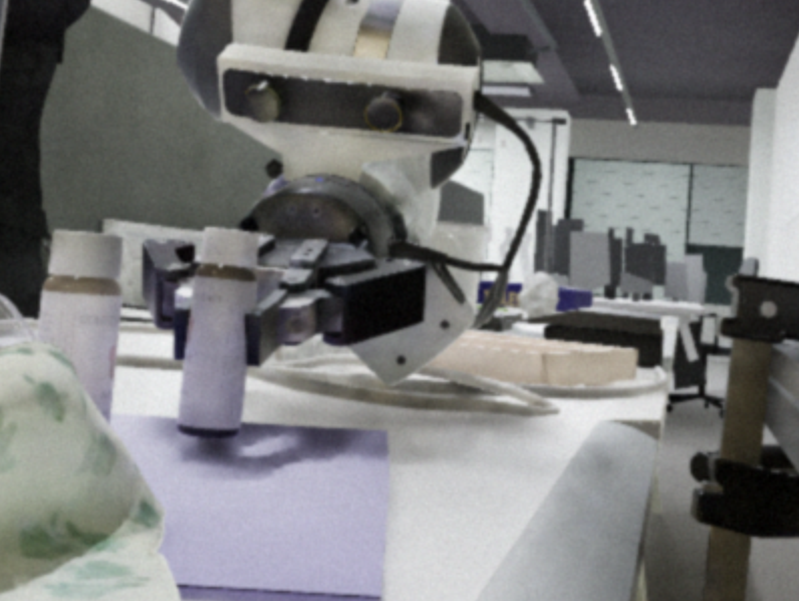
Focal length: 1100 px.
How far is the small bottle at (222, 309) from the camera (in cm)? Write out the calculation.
Actual size ~ 7.7 cm
Opposite edges: (207, 437), (232, 229)
Size in the image = sqrt((232 - 207)**2 + (437 - 229)**2) = 209 px
Depth = focal length * actual size / size in the image = 1100 * 7.7 / 209 = 40.5 cm
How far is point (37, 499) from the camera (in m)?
0.262
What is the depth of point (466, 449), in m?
0.497
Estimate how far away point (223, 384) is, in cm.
41.0
